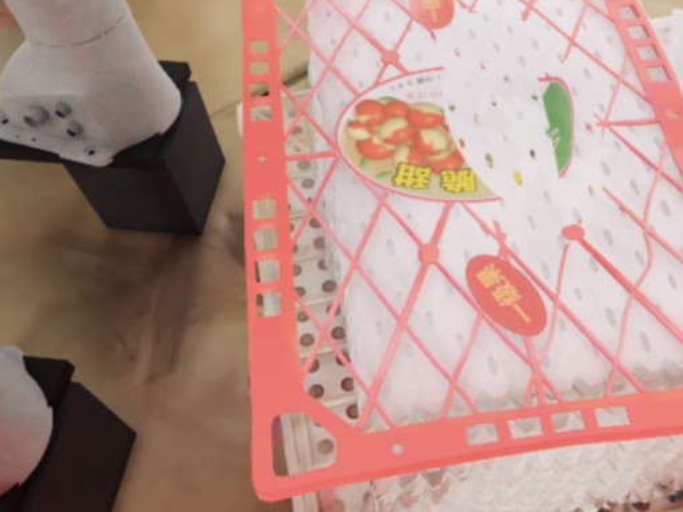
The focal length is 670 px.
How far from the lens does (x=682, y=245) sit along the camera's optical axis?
0.377 meters

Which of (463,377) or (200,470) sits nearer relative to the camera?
(463,377)

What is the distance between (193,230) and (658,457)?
2.327 ft

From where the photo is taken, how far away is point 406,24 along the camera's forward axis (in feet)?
1.620

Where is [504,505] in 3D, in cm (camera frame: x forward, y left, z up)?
(43.4, -11.0, -16.9)

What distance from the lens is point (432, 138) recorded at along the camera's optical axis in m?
0.431

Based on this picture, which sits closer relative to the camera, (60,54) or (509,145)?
(509,145)

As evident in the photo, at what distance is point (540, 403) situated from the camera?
1.075ft

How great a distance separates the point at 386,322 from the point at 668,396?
15.3cm

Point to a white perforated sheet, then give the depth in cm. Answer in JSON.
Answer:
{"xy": [589, 88], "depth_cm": 44.6}

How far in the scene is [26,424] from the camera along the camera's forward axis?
2.051ft

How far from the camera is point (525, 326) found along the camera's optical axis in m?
0.351

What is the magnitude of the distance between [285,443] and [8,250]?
0.654 metres

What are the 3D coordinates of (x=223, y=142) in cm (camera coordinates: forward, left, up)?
(107.8, 18.1, 17.5)

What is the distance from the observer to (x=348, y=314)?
380mm

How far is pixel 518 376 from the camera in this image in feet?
1.122

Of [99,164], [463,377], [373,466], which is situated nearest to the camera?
[373,466]

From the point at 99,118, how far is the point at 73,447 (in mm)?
366

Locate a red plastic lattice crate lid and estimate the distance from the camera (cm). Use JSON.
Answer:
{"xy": [286, 395], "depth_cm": 34.3}
